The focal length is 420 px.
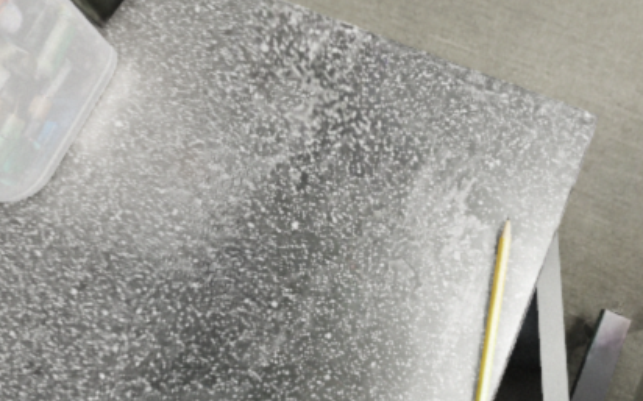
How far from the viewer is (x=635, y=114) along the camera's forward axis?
3.806ft

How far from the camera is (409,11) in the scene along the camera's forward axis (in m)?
1.32

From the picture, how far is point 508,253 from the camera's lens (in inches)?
10.41

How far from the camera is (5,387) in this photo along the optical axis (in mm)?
285

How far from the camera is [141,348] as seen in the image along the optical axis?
281 millimetres

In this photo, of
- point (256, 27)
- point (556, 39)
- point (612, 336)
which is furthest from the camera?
point (556, 39)

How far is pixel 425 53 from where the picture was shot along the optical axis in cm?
31.6

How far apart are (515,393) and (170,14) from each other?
0.41 m

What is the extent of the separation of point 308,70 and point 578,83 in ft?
3.87

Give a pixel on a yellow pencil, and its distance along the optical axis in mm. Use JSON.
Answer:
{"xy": [504, 250], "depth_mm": 265}

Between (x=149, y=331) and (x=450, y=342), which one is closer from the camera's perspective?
(x=450, y=342)

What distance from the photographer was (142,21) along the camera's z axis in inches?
13.70

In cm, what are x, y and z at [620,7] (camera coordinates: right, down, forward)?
(88.5, -55.7, 125.1)

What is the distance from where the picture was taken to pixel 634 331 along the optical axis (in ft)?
3.30

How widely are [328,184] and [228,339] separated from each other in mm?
125

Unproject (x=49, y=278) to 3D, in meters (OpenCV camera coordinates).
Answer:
(-0.187, 0.057, 0.302)

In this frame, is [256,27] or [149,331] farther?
[256,27]

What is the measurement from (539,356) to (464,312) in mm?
82
